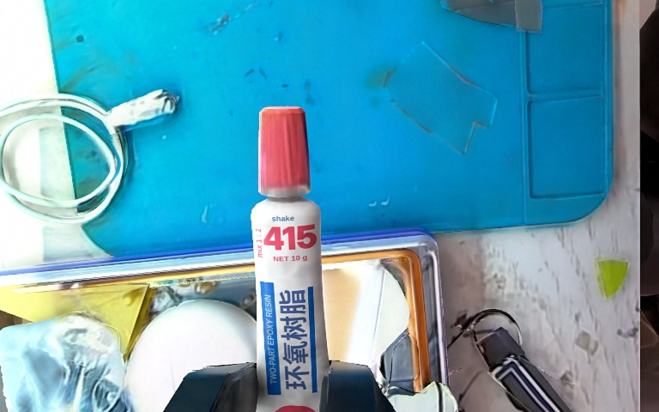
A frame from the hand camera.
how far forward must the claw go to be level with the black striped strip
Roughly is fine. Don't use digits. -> seven centimetres
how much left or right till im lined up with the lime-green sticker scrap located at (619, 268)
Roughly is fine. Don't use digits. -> right by twelve centimetres
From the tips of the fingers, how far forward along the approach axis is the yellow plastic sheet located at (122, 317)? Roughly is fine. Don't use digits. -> six centimetres
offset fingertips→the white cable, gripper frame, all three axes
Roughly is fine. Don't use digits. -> left by five centimetres, up by seven centimetres, forward by six centimetres
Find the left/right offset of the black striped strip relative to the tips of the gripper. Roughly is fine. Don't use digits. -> right by eight centimetres
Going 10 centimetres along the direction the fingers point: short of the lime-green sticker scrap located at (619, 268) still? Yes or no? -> no
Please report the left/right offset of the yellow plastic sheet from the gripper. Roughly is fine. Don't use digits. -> left by seven centimetres
